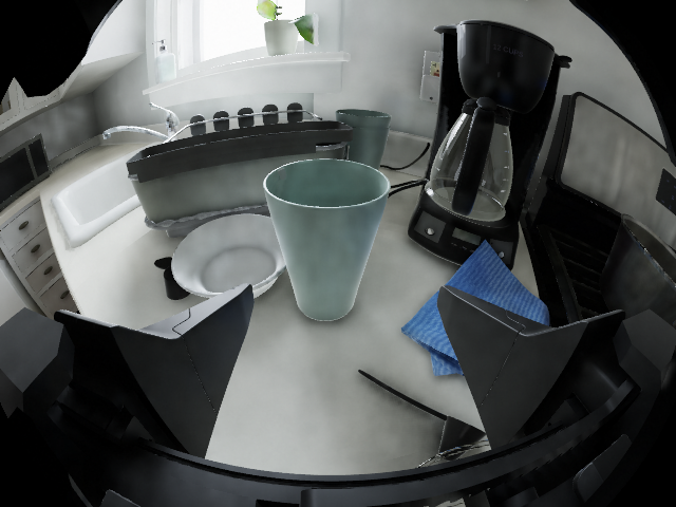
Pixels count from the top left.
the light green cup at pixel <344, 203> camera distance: 224 millimetres
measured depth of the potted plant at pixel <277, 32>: 456 millimetres
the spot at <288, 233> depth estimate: 160 millimetres
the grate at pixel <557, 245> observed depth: 298 millimetres
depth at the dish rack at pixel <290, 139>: 273 millimetres
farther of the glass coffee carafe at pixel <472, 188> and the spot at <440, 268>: the spot at <440, 268>
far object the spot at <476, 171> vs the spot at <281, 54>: the spot at <281, 54>
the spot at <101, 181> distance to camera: 644 millimetres
